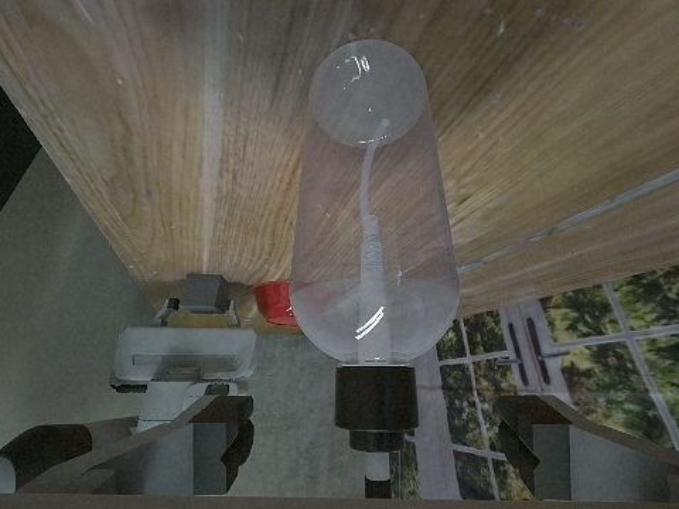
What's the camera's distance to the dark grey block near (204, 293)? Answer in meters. 0.450 m
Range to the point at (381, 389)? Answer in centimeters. 8.9 cm
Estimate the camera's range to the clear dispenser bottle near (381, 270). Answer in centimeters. 8.6 cm
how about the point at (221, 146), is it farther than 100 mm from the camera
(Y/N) Y
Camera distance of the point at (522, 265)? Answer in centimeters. 39.9 cm
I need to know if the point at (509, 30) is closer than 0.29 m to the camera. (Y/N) Y
